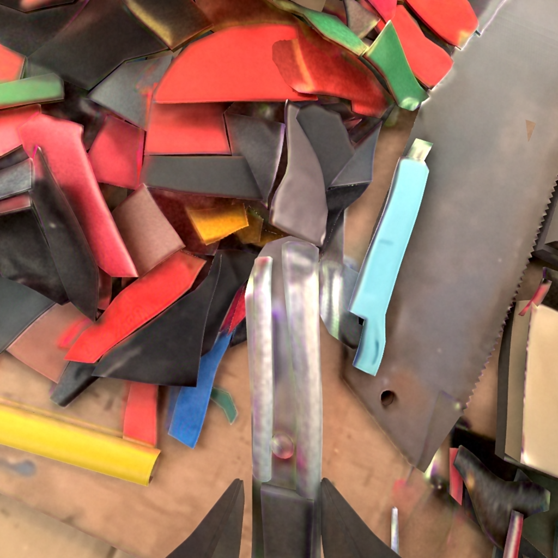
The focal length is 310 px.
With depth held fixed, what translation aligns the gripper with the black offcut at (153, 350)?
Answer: 6.6 cm to the left / 0.3 cm up
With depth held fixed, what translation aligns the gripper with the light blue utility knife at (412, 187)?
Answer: 7.7 cm to the right / 7.9 cm up
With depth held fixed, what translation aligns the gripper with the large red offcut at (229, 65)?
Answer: 2.4 cm to the left / 13.7 cm up
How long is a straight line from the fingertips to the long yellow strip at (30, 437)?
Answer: 14.5 cm
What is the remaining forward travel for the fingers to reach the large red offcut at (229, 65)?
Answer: 11.9 cm
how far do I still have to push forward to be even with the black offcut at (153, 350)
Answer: 6.8 cm
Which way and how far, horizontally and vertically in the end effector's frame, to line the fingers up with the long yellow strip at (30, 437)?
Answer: 13.1 cm to the left / 3.8 cm down
